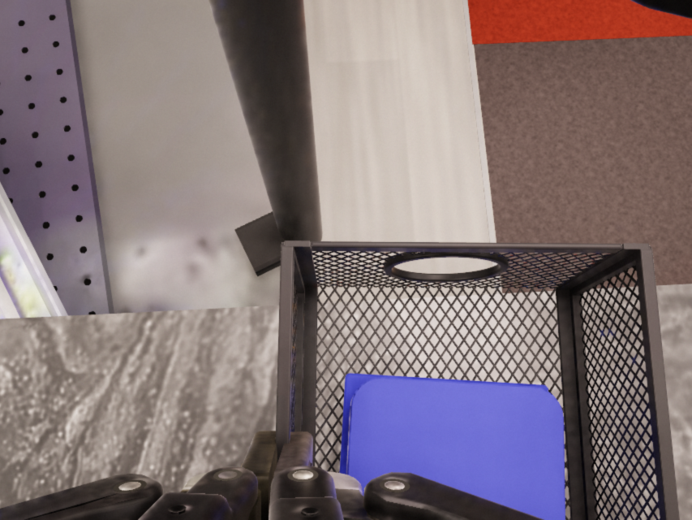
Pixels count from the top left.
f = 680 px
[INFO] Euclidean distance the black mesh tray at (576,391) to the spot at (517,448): 53 millimetres.
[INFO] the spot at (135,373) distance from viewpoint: 325 millimetres.
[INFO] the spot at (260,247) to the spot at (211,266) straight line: 43 millimetres.
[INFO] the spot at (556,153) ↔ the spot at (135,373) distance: 1239 millimetres.
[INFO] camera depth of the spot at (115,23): 572 millimetres.
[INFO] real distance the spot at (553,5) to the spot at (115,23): 1181 millimetres.
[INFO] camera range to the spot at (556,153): 1407 millimetres.
